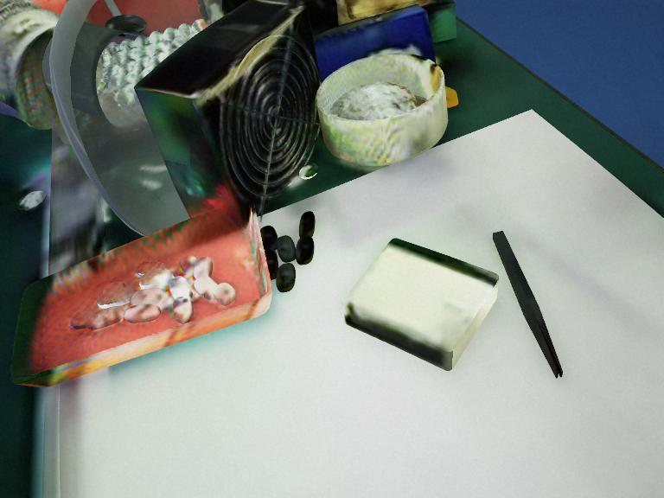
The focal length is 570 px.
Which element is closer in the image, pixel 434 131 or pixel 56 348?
pixel 56 348

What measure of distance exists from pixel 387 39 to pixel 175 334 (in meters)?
0.27

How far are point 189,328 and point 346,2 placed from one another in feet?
1.04

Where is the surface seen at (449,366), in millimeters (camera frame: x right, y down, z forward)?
(56, 56, 271)

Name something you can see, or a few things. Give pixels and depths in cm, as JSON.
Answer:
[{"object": "black tweezers", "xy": [501, 241], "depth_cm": 31.6}, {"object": "bowl", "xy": [403, 118], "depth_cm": 36.6}, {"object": "cream block", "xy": [385, 304], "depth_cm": 28.9}]

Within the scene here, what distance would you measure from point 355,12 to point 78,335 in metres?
0.32

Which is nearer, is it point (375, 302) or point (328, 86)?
point (375, 302)

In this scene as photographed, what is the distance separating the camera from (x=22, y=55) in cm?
37.4

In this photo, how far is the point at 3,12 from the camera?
0.39 meters

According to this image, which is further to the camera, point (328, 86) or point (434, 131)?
point (328, 86)

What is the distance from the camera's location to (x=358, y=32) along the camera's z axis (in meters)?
0.43

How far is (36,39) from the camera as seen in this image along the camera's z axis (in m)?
0.37

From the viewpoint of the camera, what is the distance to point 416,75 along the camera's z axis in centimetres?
42.1

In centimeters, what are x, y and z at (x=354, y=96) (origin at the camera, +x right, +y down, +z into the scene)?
(1.6, -10.7, 39.8)

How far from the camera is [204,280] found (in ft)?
1.11

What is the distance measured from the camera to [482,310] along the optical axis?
0.28 m

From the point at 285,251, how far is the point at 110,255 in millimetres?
113

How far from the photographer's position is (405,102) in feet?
1.28
